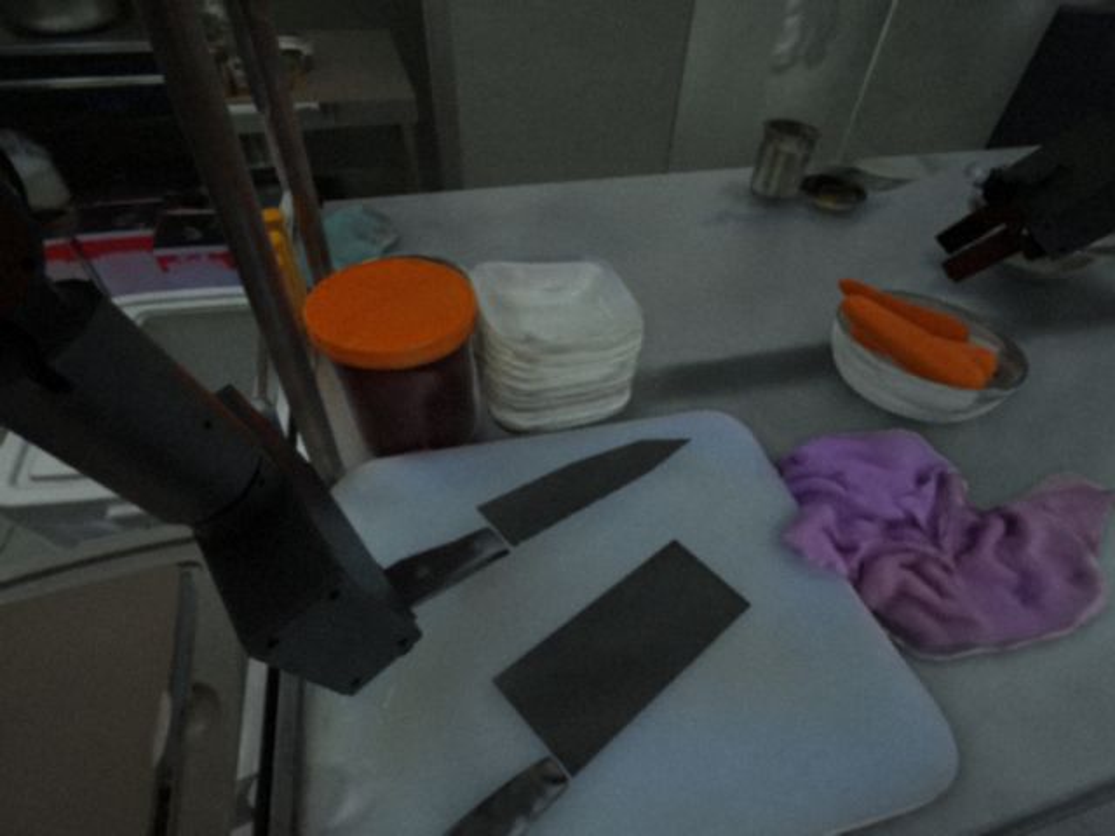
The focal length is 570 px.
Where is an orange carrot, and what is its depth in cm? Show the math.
Pixel: (871, 323)
Endpoints: (900, 365), (921, 329)
Size in pixels = sqrt((921 - 900)^2 + (365 - 329)^2) = 42 px
Physical size: about 4.2 cm
Depth = focal length * physical size / size in pixels = 570 * 4.2 / 42 = 57.0 cm
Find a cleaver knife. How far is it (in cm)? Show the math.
Pixel: (568, 704)
Endpoints: (527, 652), (614, 738)
Size in pixels = sqrt((614 - 527)^2 + (738 - 652)^2) = 122 px
Physical size: about 7.6 cm
Depth = focal length * physical size / size in pixels = 570 * 7.6 / 122 = 35.5 cm
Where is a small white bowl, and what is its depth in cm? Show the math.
Pixel: (533, 289)
Endpoints: (481, 313), (634, 297)
Size in pixels = sqrt((634 - 481)^2 + (313 - 297)^2) = 154 px
Physical size: about 14.5 cm
Depth = focal length * physical size / size in pixels = 570 * 14.5 / 154 = 53.7 cm
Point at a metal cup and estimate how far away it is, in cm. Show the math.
Pixel: (767, 178)
Endpoints: (777, 199), (795, 120)
Size in pixels = sqrt((795 - 777)^2 + (199 - 120)^2) = 81 px
Physical size: about 13.6 cm
Depth = focal length * physical size / size in pixels = 570 * 13.6 / 81 = 95.7 cm
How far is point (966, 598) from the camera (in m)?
0.438
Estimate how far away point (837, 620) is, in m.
0.426
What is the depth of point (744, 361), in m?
0.687
